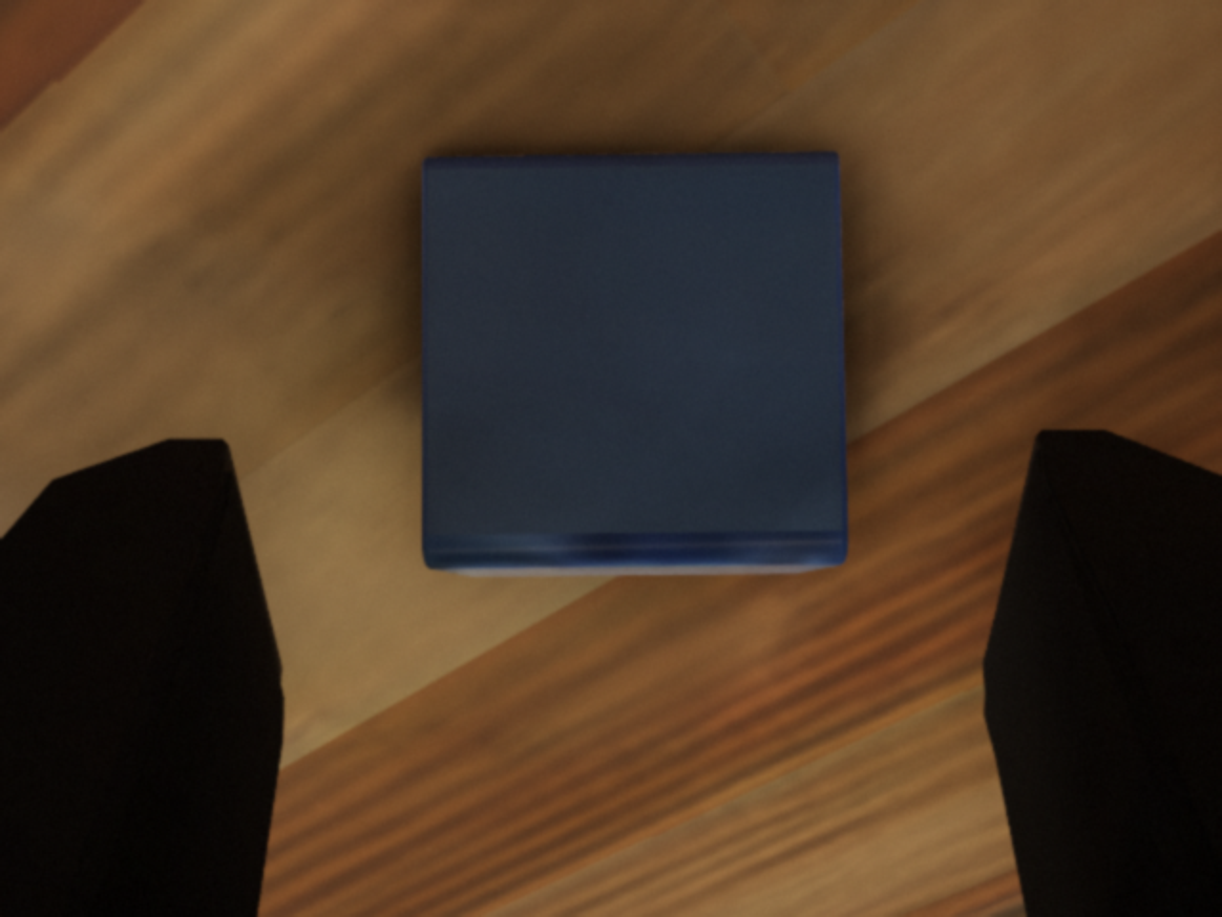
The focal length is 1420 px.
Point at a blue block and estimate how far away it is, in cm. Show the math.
Pixel: (669, 402)
Opposite edges: (422, 366), (843, 362)
Apparent span = √((843 − 422)² + (366 − 362)²) = 421 px
Physical span ≈ 2.9 cm
Distance from the camera = focal length × physical span / apparent span = 1420 × 2.9 / 421 = 9.8 cm
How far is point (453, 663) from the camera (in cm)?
13.2
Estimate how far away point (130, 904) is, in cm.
6.1
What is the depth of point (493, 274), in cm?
9.7
